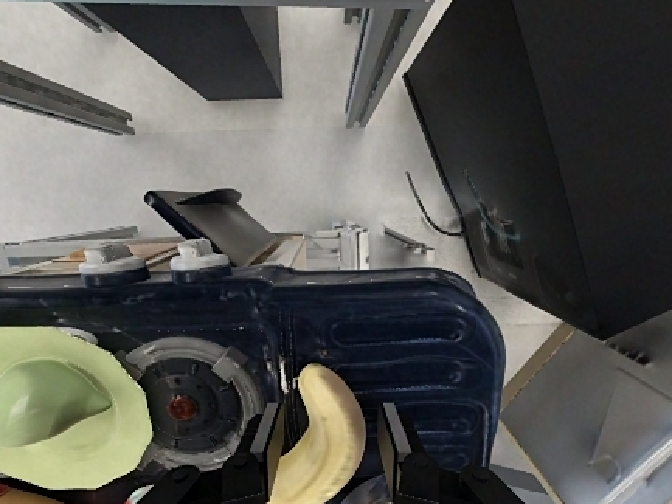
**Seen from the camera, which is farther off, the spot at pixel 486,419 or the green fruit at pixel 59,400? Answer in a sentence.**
Measured from the camera, the farther of the spot at pixel 486,419 and the green fruit at pixel 59,400 is the spot at pixel 486,419.

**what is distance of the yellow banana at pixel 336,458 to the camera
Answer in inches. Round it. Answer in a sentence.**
The camera is separated from the yellow banana at pixel 336,458 by 6 inches.

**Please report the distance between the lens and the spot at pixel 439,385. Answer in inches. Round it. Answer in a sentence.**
The distance between the lens and the spot at pixel 439,385 is 7 inches.

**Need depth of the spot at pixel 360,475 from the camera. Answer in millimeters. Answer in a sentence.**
Looking through the camera, the spot at pixel 360,475 is about 182 millimeters away.

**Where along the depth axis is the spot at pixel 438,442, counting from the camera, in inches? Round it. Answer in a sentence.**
Seen from the camera, the spot at pixel 438,442 lies at a depth of 7 inches.

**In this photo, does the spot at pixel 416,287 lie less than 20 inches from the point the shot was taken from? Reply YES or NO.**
YES

